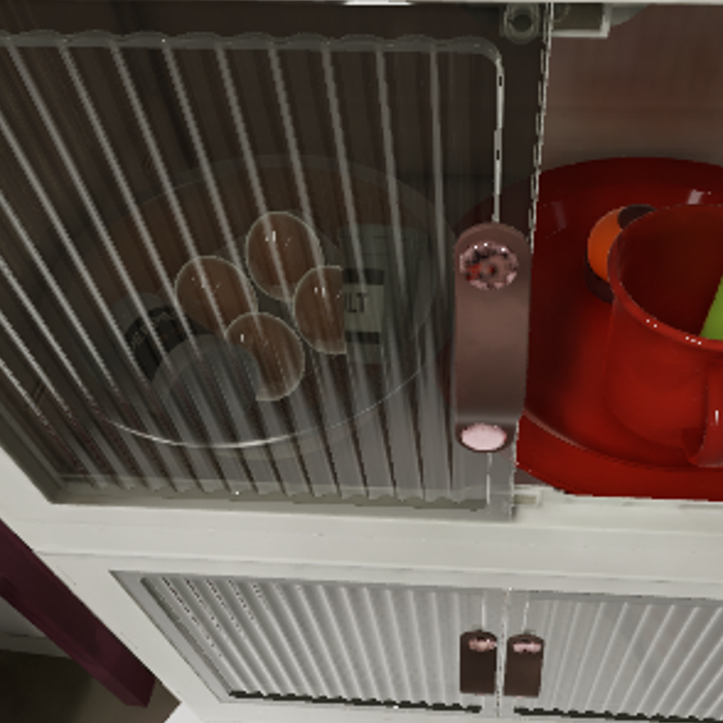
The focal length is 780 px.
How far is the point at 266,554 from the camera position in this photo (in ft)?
1.165

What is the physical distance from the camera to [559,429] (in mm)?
379

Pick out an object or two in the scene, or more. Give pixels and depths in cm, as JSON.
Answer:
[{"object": "red mug", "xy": [672, 276], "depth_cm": 38.0}]

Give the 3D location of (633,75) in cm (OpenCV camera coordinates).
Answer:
(16.1, -16.2, 46.4)

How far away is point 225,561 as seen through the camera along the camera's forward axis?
36.6cm

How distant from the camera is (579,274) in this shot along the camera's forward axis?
0.454 m

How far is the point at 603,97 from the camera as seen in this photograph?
18.78 inches

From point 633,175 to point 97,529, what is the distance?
1.185ft

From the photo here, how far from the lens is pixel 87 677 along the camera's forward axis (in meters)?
1.658

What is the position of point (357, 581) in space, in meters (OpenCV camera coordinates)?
(0.000, 0.108, 0.366)

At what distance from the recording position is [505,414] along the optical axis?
0.234 metres

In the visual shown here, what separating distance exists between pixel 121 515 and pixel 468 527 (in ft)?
0.489

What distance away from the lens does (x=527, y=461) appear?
34.5cm
